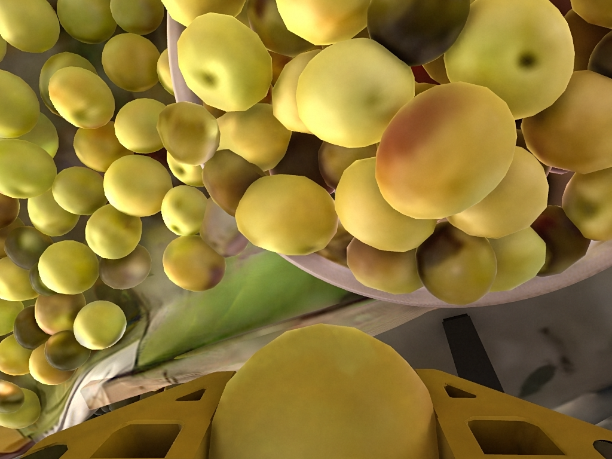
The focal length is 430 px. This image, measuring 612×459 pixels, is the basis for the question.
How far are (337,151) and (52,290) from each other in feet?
0.784

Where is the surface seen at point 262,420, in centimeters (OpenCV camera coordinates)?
(-0.6, 2.8, 6.2)

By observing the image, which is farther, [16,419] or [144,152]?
[16,419]

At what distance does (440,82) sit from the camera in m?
0.174

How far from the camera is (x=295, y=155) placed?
208 millimetres

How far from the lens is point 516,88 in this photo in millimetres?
136

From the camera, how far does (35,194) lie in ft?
0.950

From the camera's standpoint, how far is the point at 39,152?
0.935 feet

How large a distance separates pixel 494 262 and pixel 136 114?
220mm

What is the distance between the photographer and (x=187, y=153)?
0.562 feet

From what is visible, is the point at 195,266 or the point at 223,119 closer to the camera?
the point at 223,119

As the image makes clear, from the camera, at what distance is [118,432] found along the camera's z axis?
68mm

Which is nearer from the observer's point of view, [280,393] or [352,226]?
[280,393]

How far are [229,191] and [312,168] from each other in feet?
0.141

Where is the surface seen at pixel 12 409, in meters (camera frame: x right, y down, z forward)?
(-0.229, 0.141, 0.334)

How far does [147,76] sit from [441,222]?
0.686 ft

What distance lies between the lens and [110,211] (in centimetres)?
28.9
